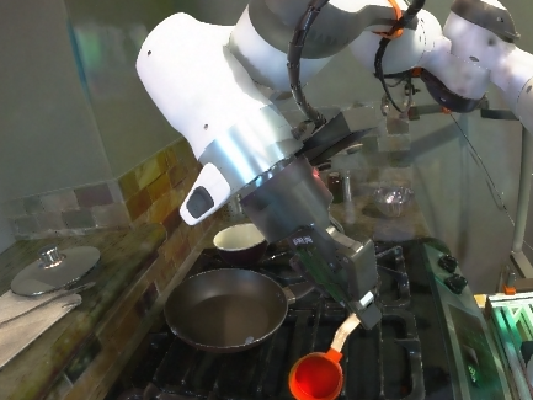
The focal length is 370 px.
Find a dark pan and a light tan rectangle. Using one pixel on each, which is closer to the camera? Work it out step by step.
Dark pan: pixel (222, 310), depth: about 63.5 cm
Light tan rectangle: pixel (5, 346), depth: about 45.8 cm
Comparison: 45.8 < 63.5
Closer to the camera: light tan rectangle
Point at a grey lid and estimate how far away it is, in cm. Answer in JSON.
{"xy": [62, 272], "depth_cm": 60.2}
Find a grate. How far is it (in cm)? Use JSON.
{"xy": [297, 348], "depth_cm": 56.5}
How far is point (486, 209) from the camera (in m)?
1.01
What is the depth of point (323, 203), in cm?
30.8
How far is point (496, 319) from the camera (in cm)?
60.3
